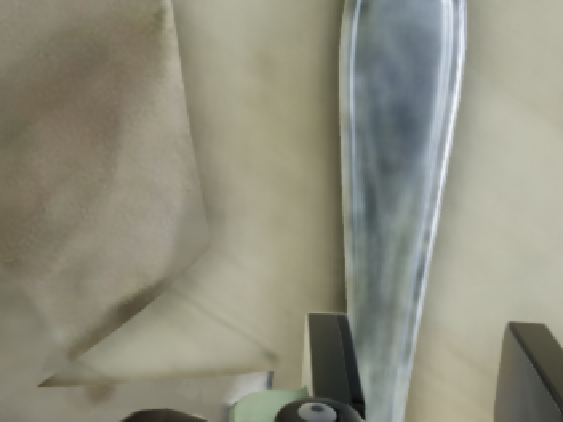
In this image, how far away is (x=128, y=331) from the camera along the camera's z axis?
191 mm

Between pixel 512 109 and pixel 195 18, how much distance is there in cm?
6.3

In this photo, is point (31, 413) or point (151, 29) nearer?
point (151, 29)

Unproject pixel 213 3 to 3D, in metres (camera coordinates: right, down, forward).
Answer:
(-0.013, -0.039, 0.176)

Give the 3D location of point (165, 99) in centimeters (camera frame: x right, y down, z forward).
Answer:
(-2.2, -2.1, 17.5)

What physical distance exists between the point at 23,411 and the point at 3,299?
0.085 ft

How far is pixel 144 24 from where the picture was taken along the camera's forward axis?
17.1cm

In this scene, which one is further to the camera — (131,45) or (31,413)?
(31,413)

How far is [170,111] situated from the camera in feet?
0.576

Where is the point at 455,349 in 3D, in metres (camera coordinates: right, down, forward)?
(0.036, 0.029, 0.194)

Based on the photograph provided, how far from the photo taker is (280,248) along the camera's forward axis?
0.617 feet

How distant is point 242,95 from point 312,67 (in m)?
0.014

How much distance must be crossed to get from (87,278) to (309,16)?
0.067m

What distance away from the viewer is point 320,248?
7.41 inches

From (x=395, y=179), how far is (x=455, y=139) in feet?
0.052

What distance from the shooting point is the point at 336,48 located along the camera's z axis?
0.586ft

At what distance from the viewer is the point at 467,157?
0.184 meters

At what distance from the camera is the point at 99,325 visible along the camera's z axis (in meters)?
0.187

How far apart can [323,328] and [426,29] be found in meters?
0.058

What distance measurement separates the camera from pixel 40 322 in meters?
0.186
